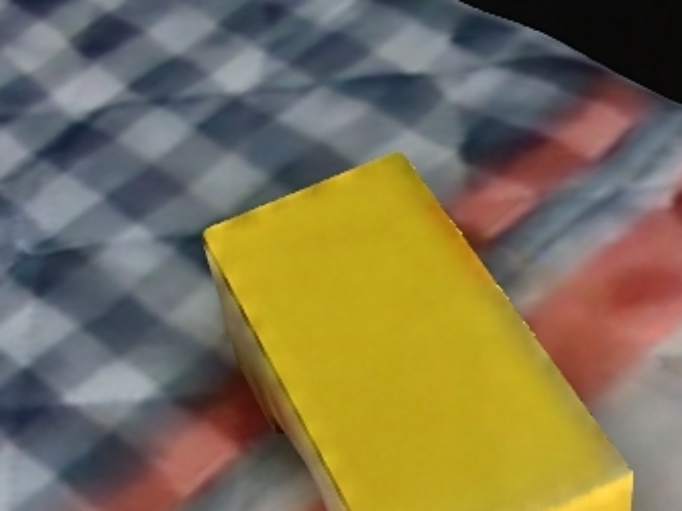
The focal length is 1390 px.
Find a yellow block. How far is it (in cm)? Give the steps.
Pixel: (465, 507)
Edge pixels: (309, 468), (543, 348)
Size in the image = √((543 - 309)² + (468 - 348)²) = 263 px
True size ≈ 3.0 cm
Depth = focal length · true size / size in the image = 1390 · 3.0 / 263 = 15.9 cm
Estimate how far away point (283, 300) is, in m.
0.170
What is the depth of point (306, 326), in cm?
16.7
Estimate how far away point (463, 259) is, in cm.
16.8
